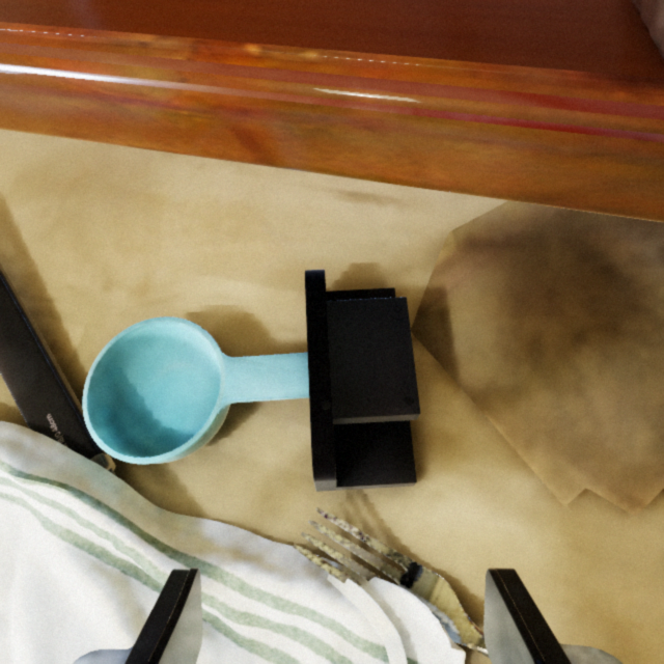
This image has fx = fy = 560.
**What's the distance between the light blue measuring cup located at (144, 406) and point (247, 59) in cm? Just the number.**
19.0

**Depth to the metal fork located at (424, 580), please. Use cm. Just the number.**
24.4

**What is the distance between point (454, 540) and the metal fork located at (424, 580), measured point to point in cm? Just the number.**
2.2

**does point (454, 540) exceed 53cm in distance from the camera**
nope

